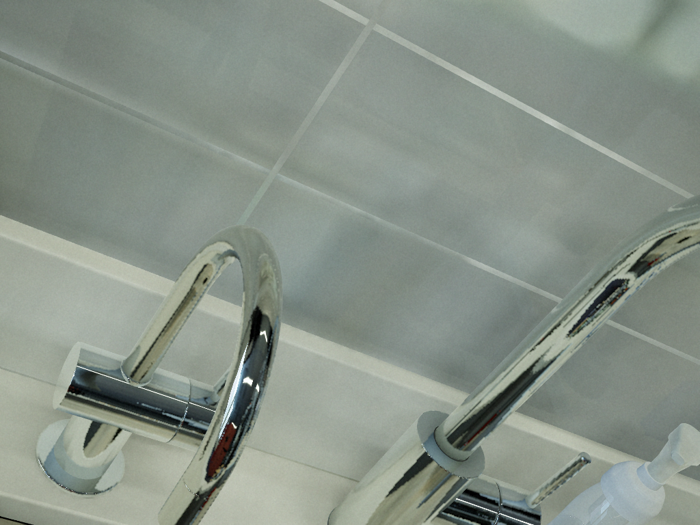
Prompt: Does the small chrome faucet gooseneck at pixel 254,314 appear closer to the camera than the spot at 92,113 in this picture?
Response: yes

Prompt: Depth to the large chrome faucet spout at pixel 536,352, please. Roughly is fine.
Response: It's roughly 56 centimetres from the lens.

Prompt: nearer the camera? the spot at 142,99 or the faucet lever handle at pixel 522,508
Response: The spot at 142,99 is nearer the lens.

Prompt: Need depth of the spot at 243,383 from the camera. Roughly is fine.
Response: I'd estimate 39 centimetres.

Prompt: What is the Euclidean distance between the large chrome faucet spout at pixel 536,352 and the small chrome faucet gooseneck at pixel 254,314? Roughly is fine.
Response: About 22 centimetres.

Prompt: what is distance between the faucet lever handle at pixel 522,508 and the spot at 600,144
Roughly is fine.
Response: approx 25 centimetres

